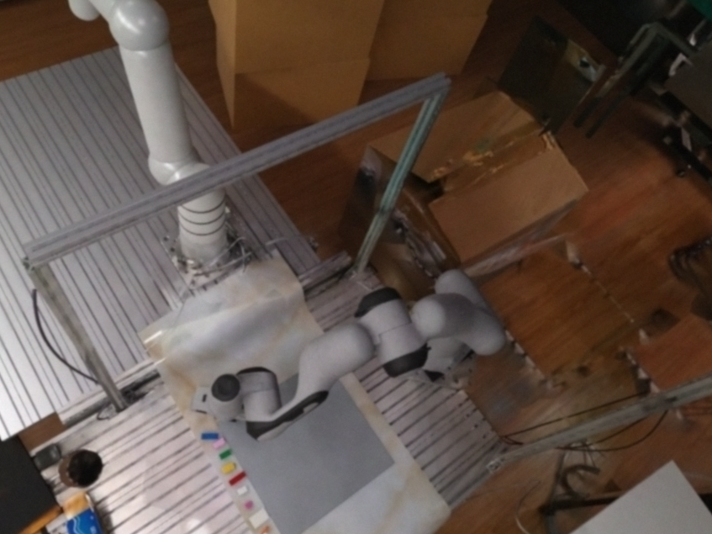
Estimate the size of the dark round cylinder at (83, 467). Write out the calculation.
True span ≈ 9.3 cm
Opposite edges: (66, 467), (102, 467)
Span in the image = 102 - 66 = 36 px
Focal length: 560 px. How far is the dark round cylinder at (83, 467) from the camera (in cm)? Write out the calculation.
Depth = focal length · true span / span in the image = 560 · 9.3 / 36 = 144.7 cm
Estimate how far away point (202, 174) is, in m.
0.947
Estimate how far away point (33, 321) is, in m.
1.612
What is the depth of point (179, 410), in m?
1.642
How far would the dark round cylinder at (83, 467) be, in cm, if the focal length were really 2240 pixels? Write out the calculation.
Depth = focal length · true span / span in the image = 2240 · 9.3 / 36 = 578.7 cm
